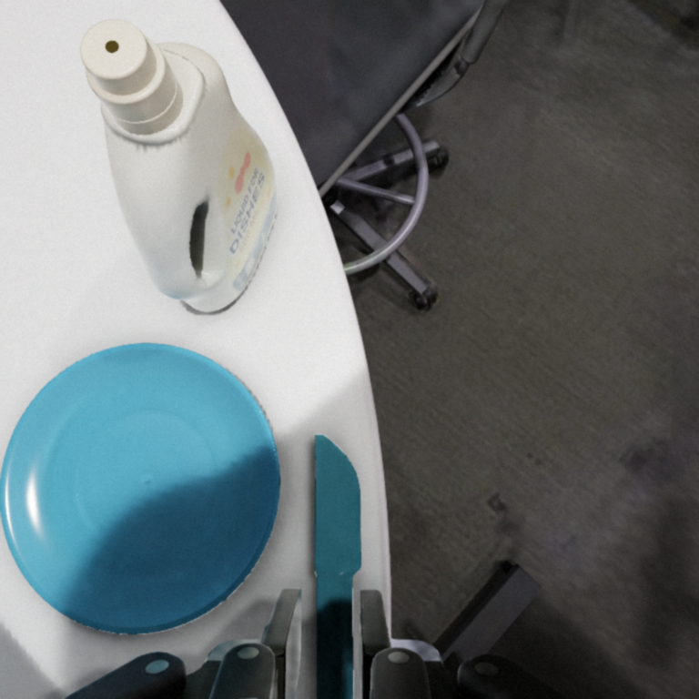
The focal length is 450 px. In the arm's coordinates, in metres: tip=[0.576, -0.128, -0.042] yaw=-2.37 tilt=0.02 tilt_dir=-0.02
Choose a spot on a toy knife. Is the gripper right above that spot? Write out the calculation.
Toy knife: at (338, 593)
Where the gripper would land: (332, 599)
Error right in the picture ≈ 0.001 m
Error up in the picture ≈ 0.001 m
Picture right, in the arm's axes = (cos(yaw), sin(yaw)) = (cos(-2.37), sin(-2.37)) = (-0.717, -0.697)
Picture up, in the arm's axes = (-sin(yaw), cos(yaw)) = (0.697, -0.717)
Move = error right × picture right + error up × picture up = 0.001 × (-0.717, -0.697) + 0.001 × (0.697, -0.717) = (0.000, -0.001) m
Target = tip + move = (0.576, -0.128) + (0.000, -0.001) = (0.576, -0.129) m
Distance to move = √(0.000² + (-0.001)²) = 0.001 m
Lined up (within 0.02 m)? 0.001 < 0.02, so yes
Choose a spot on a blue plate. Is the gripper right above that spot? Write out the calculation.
Blue plate: at (123, 435)
Where the gripper would land: (332, 599)
Error right in the picture ≈ -0.078 m
Error up in the picture ≈ 0.058 m
Picture right, in the arm's axes = (cos(yaw), sin(yaw)) = (cos(-2.37), sin(-2.37)) = (-0.717, -0.697)
Picture up, in the arm's axes = (-sin(yaw), cos(yaw)) = (0.697, -0.717)
Move = error right × picture right + error up × picture up = -0.078 × (-0.717, -0.697) + 0.058 × (0.697, -0.717) = (0.096, 0.013) m
Target = tip + move = (0.576, -0.128) + (0.096, 0.013) = (0.672, -0.115) m
Distance to move = √(0.096² + 0.013²) = 0.097 m
Lined up (within 0.02 m)? 0.097 ≥ 0.02, so no
